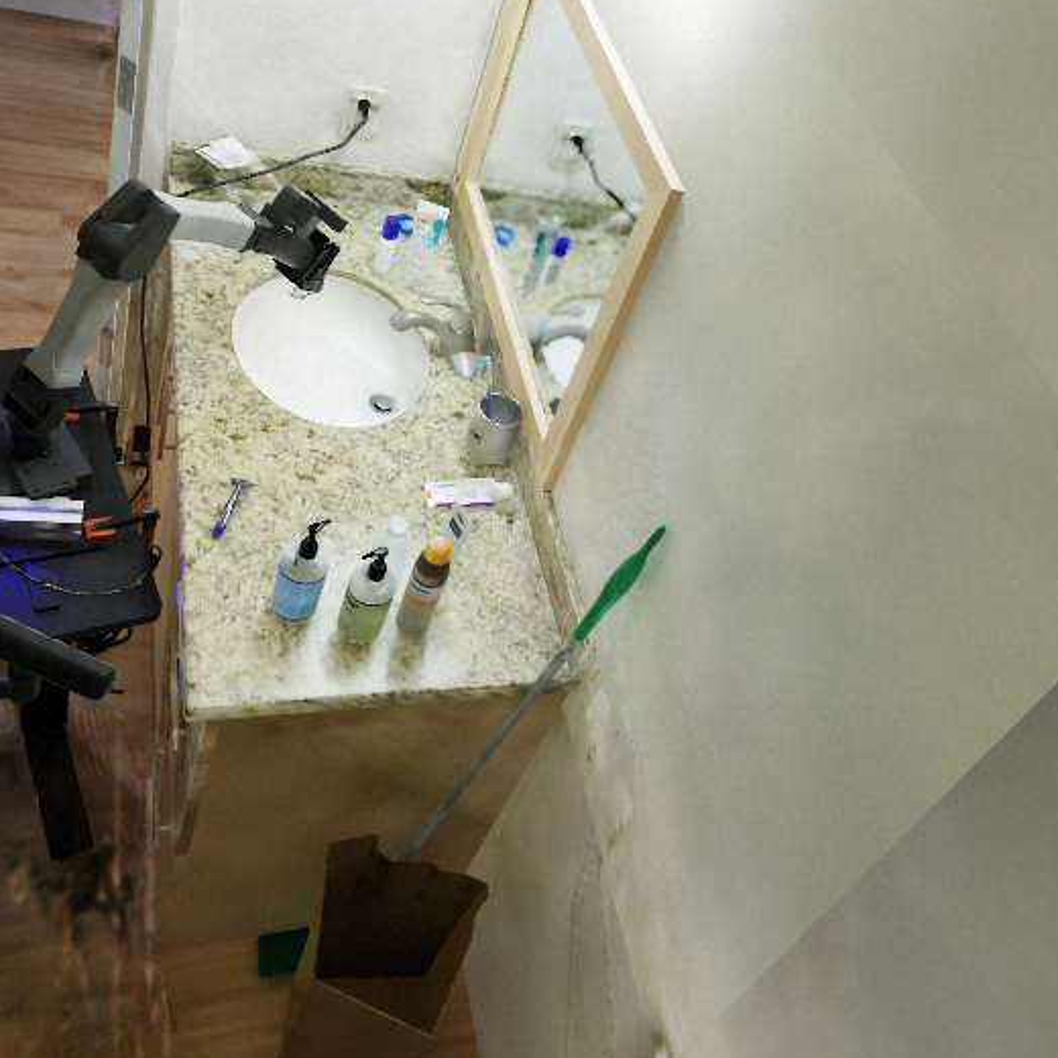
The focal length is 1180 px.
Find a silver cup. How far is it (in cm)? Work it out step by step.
Location: (497, 430)
Edge pixels: (482, 461), (505, 394)
Size in the image = √((505 - 482)² + (461 - 394)²) = 71 px
Real size ≈ 12.2 cm
Depth = focal length × real size / size in the image = 1180 × 12.2 / 71 = 202.8 cm
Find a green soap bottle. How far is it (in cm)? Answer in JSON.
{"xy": [357, 609], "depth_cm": 167.5}
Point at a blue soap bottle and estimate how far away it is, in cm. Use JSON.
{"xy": [291, 597], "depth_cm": 167.0}
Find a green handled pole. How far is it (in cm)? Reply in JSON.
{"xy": [582, 629], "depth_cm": 169.9}
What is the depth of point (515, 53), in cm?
223.2
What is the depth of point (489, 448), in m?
2.033
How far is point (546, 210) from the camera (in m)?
2.053
